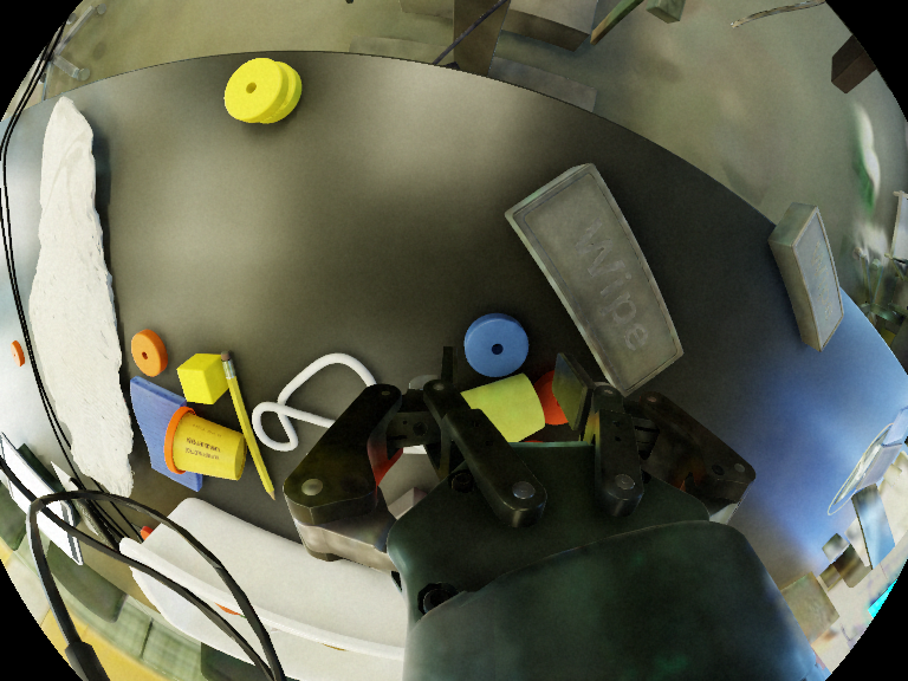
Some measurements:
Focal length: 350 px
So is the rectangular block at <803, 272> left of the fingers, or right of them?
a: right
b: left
a
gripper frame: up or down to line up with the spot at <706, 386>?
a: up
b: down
b
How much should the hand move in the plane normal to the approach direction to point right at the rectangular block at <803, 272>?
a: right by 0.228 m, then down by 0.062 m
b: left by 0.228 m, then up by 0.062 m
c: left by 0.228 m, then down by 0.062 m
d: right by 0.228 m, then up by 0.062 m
d
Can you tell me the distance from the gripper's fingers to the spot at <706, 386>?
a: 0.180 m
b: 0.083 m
a
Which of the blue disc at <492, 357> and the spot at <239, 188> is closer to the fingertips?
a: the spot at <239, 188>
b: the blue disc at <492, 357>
b
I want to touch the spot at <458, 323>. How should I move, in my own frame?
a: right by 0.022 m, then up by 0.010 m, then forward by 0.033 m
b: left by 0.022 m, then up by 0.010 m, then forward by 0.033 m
b
